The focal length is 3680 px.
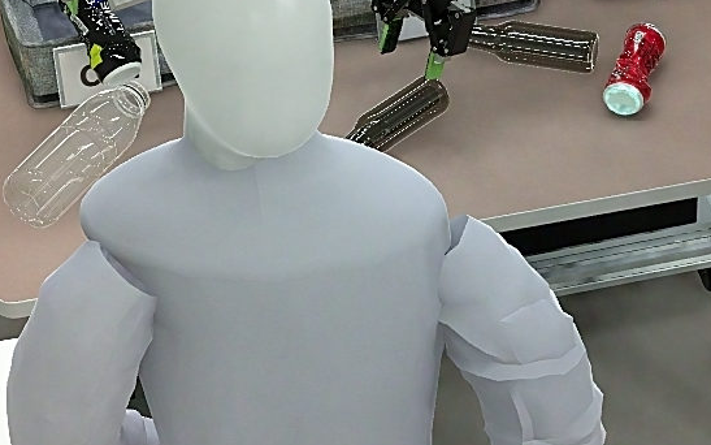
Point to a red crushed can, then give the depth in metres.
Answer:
(646,46), 4.438 metres

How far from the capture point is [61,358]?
133.81 inches

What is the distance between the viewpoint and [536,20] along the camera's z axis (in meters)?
4.55

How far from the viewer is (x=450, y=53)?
14.075 feet

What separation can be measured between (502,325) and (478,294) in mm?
39

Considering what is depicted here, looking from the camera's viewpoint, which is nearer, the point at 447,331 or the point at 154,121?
the point at 447,331

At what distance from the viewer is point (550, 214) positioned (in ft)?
14.09

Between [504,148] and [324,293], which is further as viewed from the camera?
[504,148]

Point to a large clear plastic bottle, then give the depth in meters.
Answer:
(72,172), 4.280 meters

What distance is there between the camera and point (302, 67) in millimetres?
3207

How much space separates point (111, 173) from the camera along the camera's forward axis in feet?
11.20

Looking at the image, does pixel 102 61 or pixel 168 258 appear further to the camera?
pixel 102 61

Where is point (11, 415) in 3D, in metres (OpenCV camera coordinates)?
(-0.327, 0.183, 3.497)

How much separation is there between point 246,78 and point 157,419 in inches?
18.63

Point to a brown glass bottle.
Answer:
(386, 115)

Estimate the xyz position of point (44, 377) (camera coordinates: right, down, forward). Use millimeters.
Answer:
(-289, 144, 3422)

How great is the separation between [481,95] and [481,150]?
102 millimetres

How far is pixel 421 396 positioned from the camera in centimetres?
351.2

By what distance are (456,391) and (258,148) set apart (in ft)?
6.81

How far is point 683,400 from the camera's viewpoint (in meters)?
5.27
